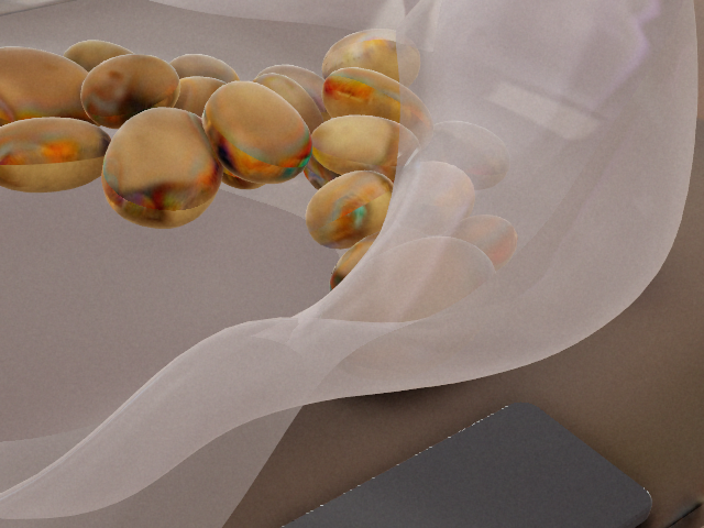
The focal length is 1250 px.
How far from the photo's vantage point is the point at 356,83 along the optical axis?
636 mm

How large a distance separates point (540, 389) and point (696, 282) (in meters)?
0.130

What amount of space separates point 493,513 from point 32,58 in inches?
13.64

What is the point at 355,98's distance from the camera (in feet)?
2.079

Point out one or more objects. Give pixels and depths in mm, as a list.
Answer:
- potato [141, 172]: 574 mm

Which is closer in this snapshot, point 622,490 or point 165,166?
point 622,490

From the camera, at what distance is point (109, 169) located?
0.584m

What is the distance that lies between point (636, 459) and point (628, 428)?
0.73 inches

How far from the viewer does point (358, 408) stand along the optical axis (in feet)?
1.688

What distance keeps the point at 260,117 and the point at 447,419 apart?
17.2cm

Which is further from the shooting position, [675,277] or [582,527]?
[675,277]

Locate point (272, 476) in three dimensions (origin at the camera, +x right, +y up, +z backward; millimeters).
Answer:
(-31, -81, -477)

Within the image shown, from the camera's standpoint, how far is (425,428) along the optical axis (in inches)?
20.03

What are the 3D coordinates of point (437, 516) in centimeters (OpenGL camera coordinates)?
(3.1, -9.3, -45.8)

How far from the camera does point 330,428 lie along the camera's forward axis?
0.503 metres

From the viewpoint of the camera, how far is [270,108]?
1.937 feet

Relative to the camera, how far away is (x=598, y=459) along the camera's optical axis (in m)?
0.493

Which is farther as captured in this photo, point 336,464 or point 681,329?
point 681,329
